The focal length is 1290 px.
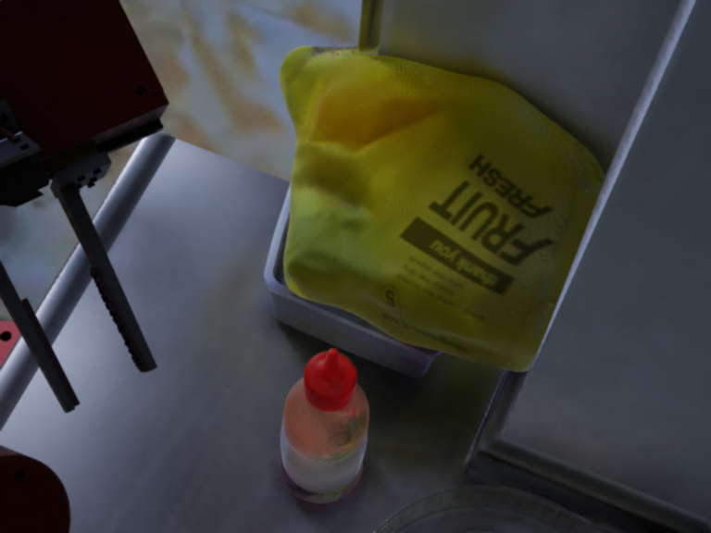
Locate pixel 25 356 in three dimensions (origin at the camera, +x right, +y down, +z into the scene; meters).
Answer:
(-0.235, 0.064, 0.916)

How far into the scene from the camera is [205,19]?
203.9 centimetres

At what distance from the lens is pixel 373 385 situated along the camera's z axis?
0.93 meters

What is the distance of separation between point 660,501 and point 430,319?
0.676ft

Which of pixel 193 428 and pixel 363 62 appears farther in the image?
pixel 193 428

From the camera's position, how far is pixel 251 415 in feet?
2.98

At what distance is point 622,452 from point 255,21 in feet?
4.48

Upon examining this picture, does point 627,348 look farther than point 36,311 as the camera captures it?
No

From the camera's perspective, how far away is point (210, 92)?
6.460 ft

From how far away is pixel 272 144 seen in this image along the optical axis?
6.330ft

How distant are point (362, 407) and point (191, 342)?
0.18 meters

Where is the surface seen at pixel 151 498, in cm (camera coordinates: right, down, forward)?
(-13.9, 15.7, 87.4)

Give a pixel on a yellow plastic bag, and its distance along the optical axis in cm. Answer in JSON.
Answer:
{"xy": [387, 215], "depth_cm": 78.9}

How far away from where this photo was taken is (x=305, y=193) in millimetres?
850

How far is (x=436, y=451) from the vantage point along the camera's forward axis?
0.90 metres

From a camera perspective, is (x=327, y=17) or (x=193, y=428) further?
(x=327, y=17)

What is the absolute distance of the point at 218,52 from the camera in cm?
200.8

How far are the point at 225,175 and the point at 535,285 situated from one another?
0.32m
